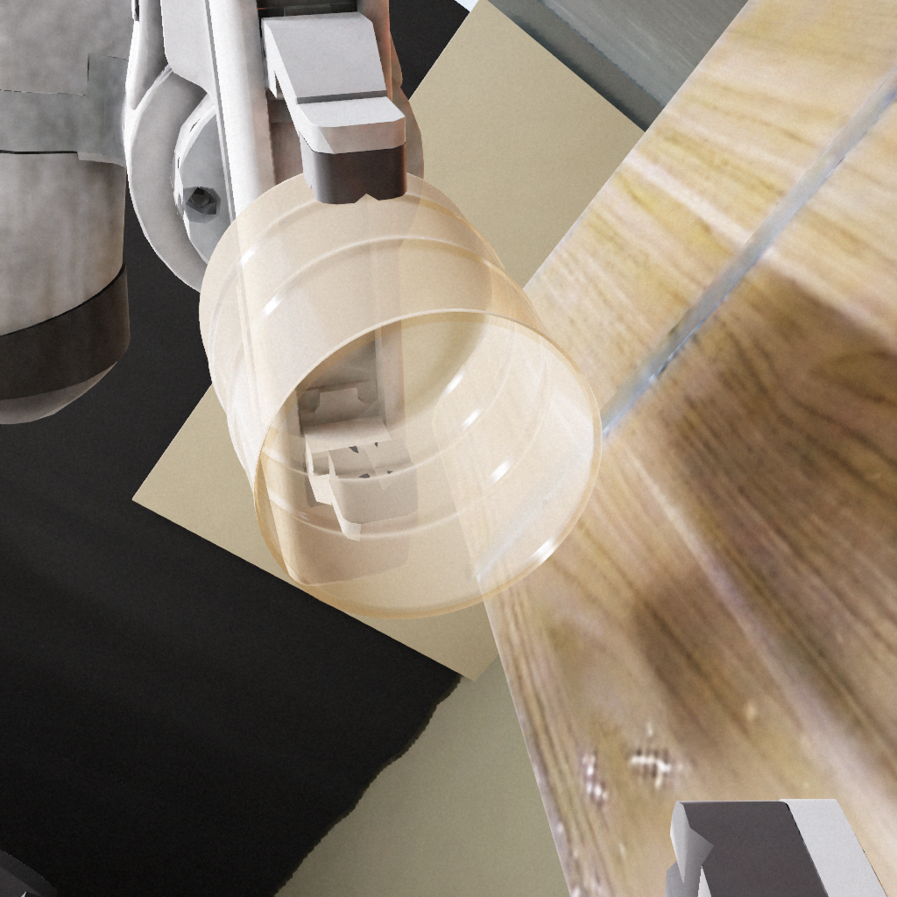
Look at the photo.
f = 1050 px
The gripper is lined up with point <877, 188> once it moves 197 mm to the right and 14 mm up.
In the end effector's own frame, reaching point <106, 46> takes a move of 91 mm to the left, 70 mm up and 277 mm forward.
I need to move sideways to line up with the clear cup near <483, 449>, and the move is 25 mm to the right.
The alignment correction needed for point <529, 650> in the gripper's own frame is 54 mm to the right and 186 mm down.
